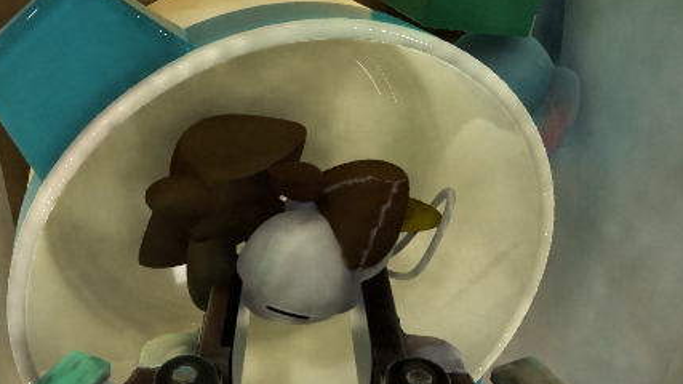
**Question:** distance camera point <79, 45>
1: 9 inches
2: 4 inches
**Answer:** 2

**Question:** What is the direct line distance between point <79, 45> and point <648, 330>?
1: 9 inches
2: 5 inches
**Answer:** 2

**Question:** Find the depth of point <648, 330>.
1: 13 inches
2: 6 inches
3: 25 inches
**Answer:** 2

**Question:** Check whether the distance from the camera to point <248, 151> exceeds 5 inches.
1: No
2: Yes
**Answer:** 2

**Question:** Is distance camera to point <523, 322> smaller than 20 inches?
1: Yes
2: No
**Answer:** 1

